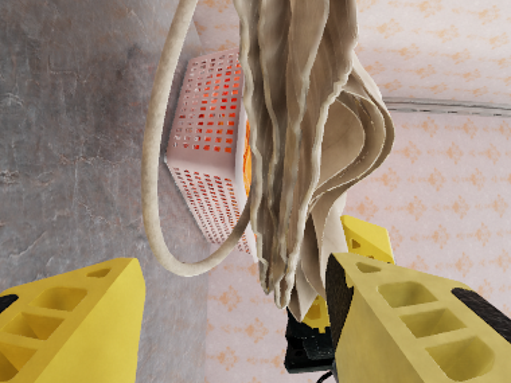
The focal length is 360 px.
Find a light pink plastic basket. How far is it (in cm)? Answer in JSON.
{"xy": [190, 160], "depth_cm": 43.0}
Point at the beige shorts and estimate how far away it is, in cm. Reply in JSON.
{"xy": [297, 53], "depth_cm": 9.8}
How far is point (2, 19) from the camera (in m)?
0.154
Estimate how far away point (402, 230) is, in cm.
77.4
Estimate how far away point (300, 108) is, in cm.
10.4
